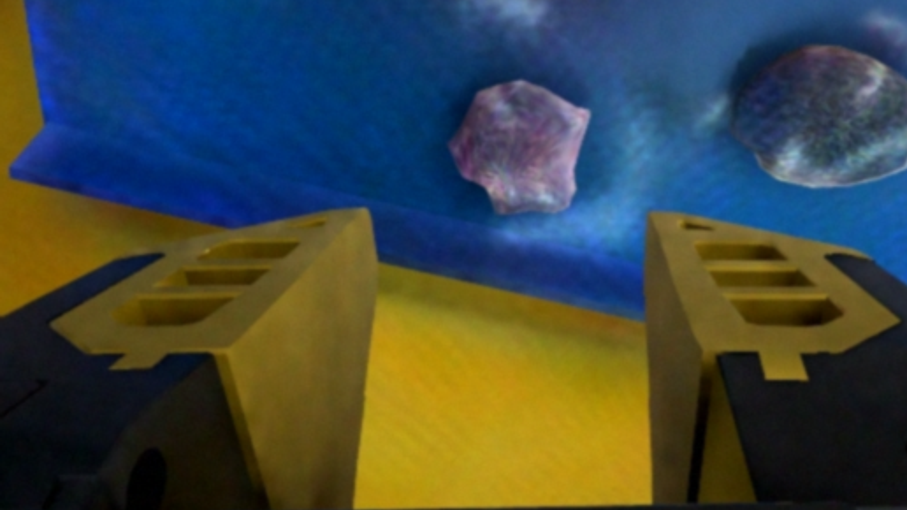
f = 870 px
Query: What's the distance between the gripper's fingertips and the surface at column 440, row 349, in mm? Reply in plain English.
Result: Straight-line range from the fingertips to the surface at column 440, row 349: 133 millimeters.
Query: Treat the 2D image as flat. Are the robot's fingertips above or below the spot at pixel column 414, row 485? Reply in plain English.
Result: In the 2D image, the robot's fingertips are above the spot at pixel column 414, row 485.
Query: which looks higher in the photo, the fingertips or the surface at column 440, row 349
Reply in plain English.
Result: In the photo, the fingertips appear higher than the surface at column 440, row 349.
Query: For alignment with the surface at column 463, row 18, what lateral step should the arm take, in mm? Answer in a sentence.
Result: Laterally, the surface at column 463, row 18 lies away from the gripper tips by 11 millimeters left.
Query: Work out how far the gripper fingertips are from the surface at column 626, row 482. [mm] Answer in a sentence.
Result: The distance separating the surface at column 626, row 482 from the fingertips is 188 millimeters.
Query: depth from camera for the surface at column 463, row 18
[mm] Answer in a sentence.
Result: The distance between the lens and the surface at column 463, row 18 is 171 millimeters.
